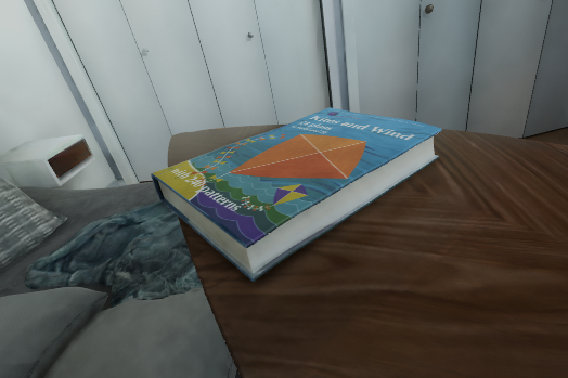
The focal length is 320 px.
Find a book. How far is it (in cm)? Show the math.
Location: (343, 153)
Edge pixels: (194, 230), (433, 141)
Size in pixels = √((433 − 194)² + (230 − 141)²) = 255 px
True size ≈ 23.7 cm
Depth = focal length × true size ÷ size in pixels = 320 × 23.7 ÷ 255 = 29.7 cm
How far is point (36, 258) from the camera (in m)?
1.061
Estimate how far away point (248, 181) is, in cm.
25.8
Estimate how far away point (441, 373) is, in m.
0.146
